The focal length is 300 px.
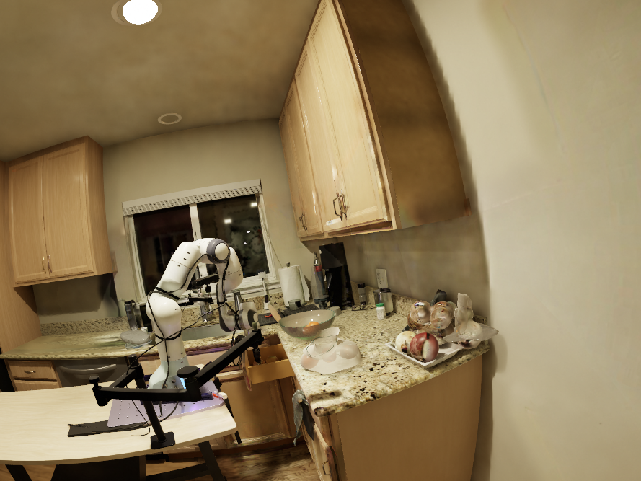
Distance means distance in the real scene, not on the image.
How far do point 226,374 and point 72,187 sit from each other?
1.712 meters

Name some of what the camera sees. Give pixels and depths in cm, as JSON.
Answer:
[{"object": "black soda maker", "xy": [343, 287], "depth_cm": 183.8}, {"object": "bowl", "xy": [295, 328], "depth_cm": 129.7}, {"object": "paper towel roll", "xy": [291, 280], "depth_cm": 211.2}, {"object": "cabinet door", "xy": [363, 179], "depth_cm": 101.0}, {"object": "white tray", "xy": [443, 353], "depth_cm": 92.9}, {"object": "translucent produce bag", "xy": [335, 356], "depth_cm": 99.4}]

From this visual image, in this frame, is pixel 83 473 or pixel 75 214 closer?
pixel 83 473

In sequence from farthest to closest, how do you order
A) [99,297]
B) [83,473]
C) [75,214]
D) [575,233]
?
1. [99,297]
2. [75,214]
3. [83,473]
4. [575,233]

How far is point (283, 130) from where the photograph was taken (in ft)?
7.088

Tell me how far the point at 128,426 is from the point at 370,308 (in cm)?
142.1

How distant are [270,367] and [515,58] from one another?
155.3 cm

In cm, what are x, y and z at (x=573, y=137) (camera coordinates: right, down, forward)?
(62.2, -23.9, 50.4)

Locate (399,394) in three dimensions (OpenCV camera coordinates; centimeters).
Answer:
(26.5, 50.6, 86.0)

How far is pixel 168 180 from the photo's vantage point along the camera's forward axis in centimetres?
206.5

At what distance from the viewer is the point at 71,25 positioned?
2.170ft

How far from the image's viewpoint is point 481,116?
0.789 m

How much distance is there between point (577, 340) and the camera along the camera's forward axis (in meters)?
0.556

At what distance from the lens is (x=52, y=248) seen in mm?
1533

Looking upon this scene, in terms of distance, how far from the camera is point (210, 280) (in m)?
1.476

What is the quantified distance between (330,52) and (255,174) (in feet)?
4.500

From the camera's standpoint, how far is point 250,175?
88.14 inches

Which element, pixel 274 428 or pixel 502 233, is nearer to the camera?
pixel 502 233
